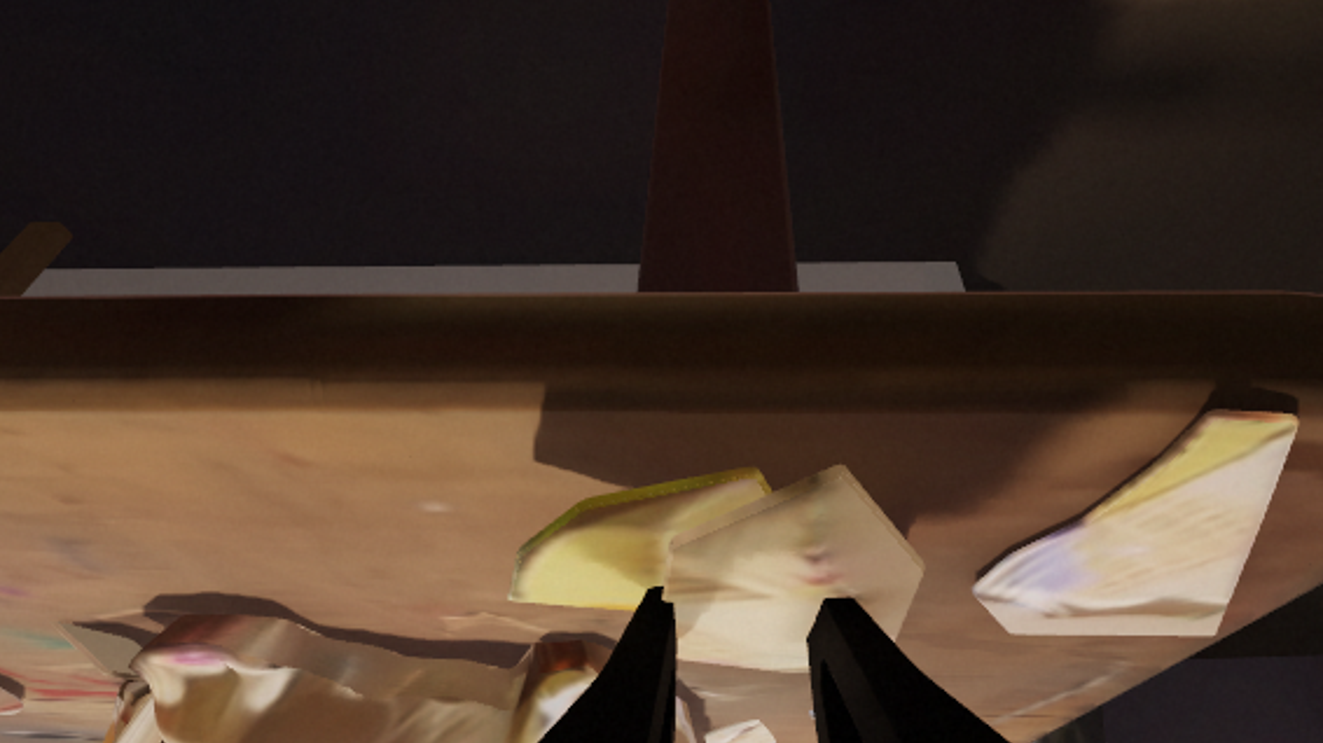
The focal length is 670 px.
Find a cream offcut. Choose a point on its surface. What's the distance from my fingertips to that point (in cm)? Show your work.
Where the fingertips would meet: at (742, 597), depth: about 12.0 cm
Cream offcut: at (784, 540), depth: about 8.6 cm
Forward = object depth - fingertip depth = 8.6 - 12.0 = -3.4 cm
Right of the fingertips: about 0.3 cm
Down from the fingertips: about -1.7 cm
Distance = sqrt(forward^2 + right^2 + down^2) = sqrt((-3.4)^2 + 0.3^2 + (-1.7)^2) = 3.8 cm
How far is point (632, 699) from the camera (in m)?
0.078
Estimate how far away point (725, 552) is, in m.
0.088
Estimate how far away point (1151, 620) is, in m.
0.157
